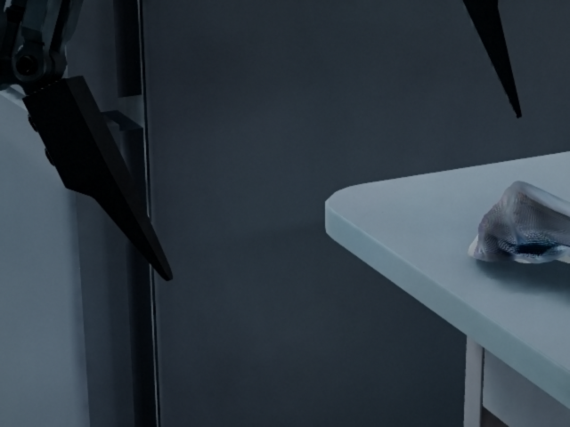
point <159, 295> z-depth (cm):
94.9
closer to camera (point <84, 121> vs point <532, 110>):
point <84, 121>
point <27, 89> to point <403, 147> straight line (cm):
64.9
point <27, 89>-to-point <403, 147> depth gap (cm):
63.1
camera depth of point <258, 265> (cm):
97.7
point <559, 60> distance from lens (cm):
104.2
